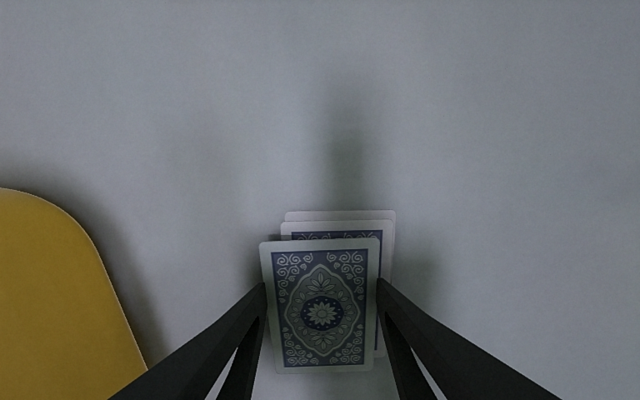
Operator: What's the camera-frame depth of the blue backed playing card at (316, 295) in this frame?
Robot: The estimated depth of the blue backed playing card at (316, 295) from the camera is 10.4 cm.
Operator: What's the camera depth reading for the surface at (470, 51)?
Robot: The surface at (470, 51) is at a depth of 8.9 cm.
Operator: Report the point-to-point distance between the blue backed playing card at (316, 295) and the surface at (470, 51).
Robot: The Euclidean distance from the blue backed playing card at (316, 295) to the surface at (470, 51) measures 13.3 cm.
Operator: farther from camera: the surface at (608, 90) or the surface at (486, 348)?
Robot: Of the surface at (608, 90) and the surface at (486, 348), the more distant from the viewpoint is the surface at (486, 348).
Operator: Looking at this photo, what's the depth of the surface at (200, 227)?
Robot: Relative to the camera, the surface at (200, 227) sits at a depth of 10.7 cm.
